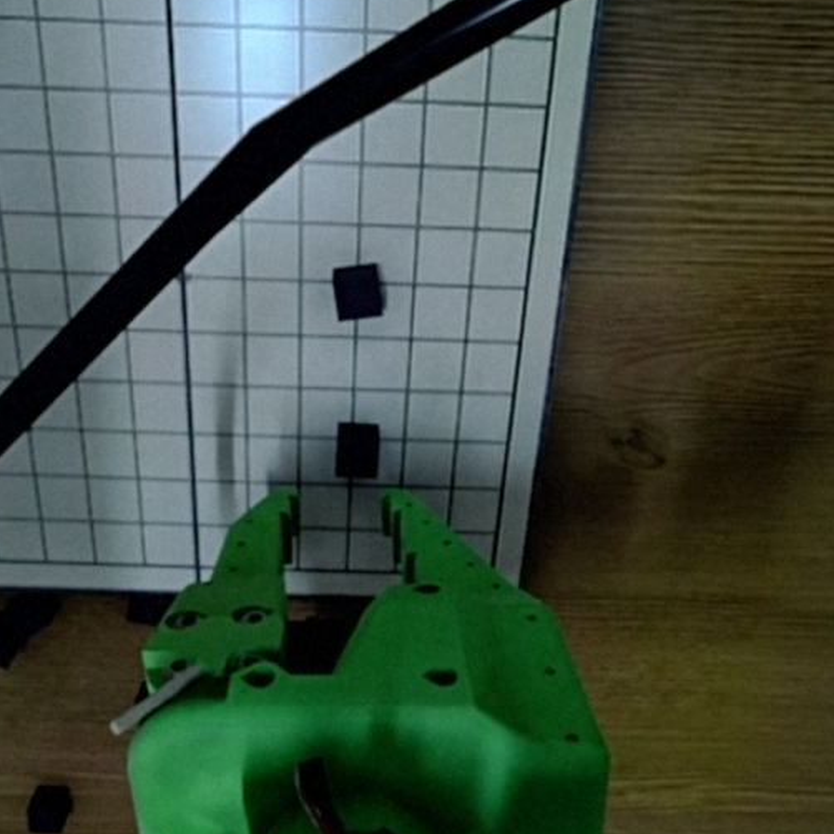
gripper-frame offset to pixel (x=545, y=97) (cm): 5 to the right; 9 up; 1 forward
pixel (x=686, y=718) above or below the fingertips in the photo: below
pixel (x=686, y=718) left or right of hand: right
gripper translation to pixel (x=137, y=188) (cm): 4 to the left; 8 up; 1 forward
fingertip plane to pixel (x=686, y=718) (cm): 3
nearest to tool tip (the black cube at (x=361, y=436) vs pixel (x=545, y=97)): black cube at (x=361, y=436)
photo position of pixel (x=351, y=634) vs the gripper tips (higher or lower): lower
